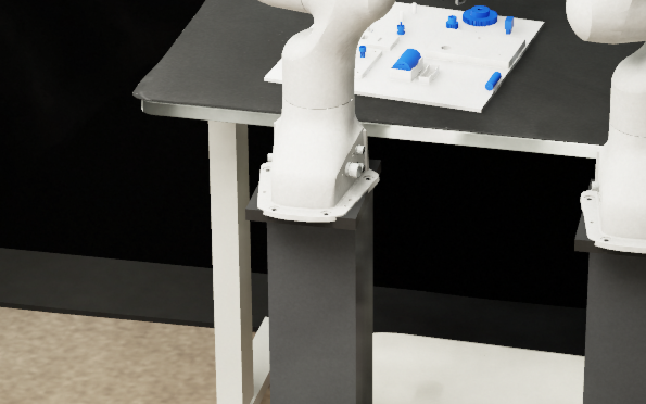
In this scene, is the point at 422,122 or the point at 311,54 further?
the point at 422,122

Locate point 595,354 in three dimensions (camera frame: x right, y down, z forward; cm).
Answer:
(41.9, 23.5, 395.5)

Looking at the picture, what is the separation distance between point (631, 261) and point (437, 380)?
0.660 meters

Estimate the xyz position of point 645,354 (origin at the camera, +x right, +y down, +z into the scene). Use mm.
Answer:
(494, 234, 3936)

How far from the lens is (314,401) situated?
13.461ft

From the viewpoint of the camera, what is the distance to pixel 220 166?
4.597 metres

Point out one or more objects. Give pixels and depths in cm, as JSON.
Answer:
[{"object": "dark grey strip", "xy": [0, 274], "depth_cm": 536.9}]

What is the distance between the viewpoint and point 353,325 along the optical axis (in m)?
4.023

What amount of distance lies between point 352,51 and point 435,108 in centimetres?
40.9

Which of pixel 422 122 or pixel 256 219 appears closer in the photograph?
pixel 256 219

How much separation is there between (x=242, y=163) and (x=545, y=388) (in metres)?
0.692

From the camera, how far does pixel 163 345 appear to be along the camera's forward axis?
5.126 metres

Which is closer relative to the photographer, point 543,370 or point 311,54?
point 311,54

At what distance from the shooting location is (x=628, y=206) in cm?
376.8

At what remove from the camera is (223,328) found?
4752 mm

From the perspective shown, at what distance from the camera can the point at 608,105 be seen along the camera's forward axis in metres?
4.240

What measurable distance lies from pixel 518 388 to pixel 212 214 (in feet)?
2.158

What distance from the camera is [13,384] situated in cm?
499.7
